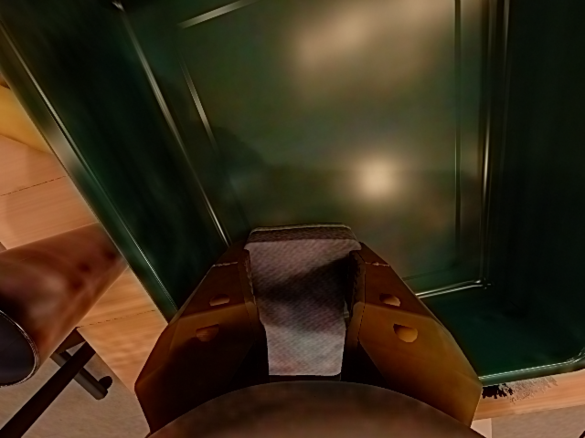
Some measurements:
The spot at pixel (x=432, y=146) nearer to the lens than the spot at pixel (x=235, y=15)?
Nope.
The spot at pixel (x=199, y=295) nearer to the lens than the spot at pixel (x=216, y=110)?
Yep.
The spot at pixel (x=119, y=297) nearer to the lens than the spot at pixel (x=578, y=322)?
Nope.
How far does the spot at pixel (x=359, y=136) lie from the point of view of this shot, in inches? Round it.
7
